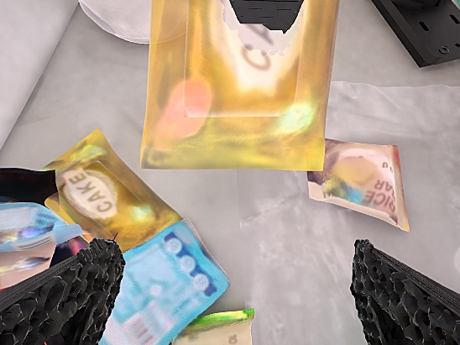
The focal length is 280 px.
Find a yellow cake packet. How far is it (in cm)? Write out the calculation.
Position in the image: (194, 109)
Opposite edges: (147, 82), (330, 84)
Apparent size = √((330 − 147)² + (84 − 82)²) = 183 px
True size ≈ 6.7 cm
Distance = focal length × true size / apparent size = 280 × 6.7 / 183 = 10.3 cm
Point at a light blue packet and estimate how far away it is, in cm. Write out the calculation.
Position in the image: (5, 222)
Opposite edges: (2, 202), (2, 251)
Apparent size = 251 − 202 = 49 px
True size ≈ 3.0 cm
Distance = focal length × true size / apparent size = 280 × 3.0 / 49 = 17.1 cm
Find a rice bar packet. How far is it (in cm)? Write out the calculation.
Position in the image: (353, 175)
Opposite edges: (355, 210), (378, 145)
Apparent size = √((378 − 355)² + (210 − 145)²) = 69 px
True size ≈ 6.0 cm
Distance = focal length × true size / apparent size = 280 × 6.0 / 69 = 24.3 cm
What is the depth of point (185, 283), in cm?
20.5
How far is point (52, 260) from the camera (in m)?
0.20
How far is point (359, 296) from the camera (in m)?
0.09
